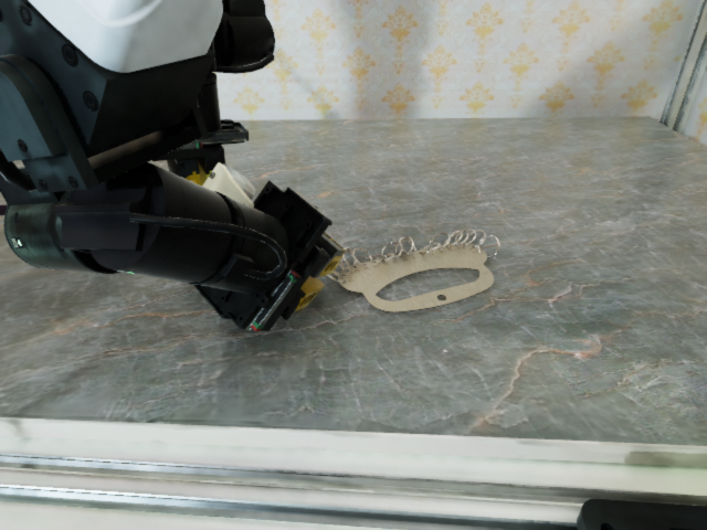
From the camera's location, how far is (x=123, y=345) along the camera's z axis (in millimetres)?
364

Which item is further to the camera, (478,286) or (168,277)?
(478,286)

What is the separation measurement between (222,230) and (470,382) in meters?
0.203

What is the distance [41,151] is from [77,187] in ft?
0.061

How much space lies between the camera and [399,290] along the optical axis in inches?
16.27

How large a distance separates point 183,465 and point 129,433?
4.4cm

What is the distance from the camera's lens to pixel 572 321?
372mm

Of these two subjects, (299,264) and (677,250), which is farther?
(677,250)

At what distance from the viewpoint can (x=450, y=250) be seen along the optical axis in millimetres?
461

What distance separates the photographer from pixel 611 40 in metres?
0.778

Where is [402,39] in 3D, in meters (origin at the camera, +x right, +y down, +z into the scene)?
(0.086, -0.395, 0.803)

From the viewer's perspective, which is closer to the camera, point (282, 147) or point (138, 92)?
point (138, 92)

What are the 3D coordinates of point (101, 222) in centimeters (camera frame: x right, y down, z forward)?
(-12.6, -2.1, 22.8)

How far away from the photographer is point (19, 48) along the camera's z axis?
18.0cm

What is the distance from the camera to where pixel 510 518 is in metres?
0.244

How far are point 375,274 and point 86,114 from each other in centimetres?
28.5

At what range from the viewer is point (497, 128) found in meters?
0.801
